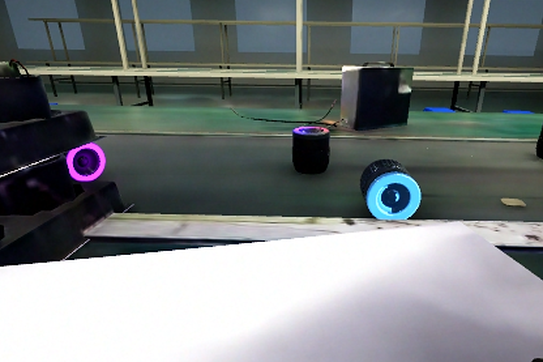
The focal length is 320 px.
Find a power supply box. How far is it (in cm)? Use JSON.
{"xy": [360, 93], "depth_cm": 74.1}
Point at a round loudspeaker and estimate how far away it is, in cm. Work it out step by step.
Pixel: (306, 140)
Edges: (292, 150), (330, 150)
Size in pixels = 330 - 292 = 38 px
Real size: about 5.8 cm
Depth = focal length * real size / size in pixels = 320 * 5.8 / 38 = 48.8 cm
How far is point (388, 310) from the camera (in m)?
0.172
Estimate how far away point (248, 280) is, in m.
0.193
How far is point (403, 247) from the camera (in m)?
0.229
